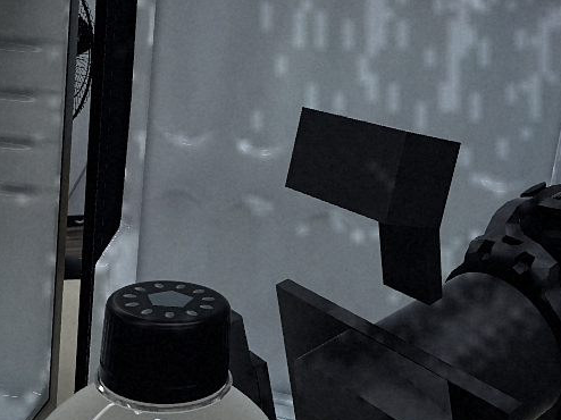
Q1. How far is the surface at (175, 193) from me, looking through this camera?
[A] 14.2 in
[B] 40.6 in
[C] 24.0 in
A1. C

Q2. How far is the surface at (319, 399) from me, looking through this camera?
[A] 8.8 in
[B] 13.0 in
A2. A

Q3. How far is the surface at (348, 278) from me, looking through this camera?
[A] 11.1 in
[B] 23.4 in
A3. B

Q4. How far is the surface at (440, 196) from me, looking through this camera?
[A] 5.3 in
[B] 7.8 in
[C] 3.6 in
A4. B

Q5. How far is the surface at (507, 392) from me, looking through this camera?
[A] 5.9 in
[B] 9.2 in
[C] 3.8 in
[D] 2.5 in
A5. B

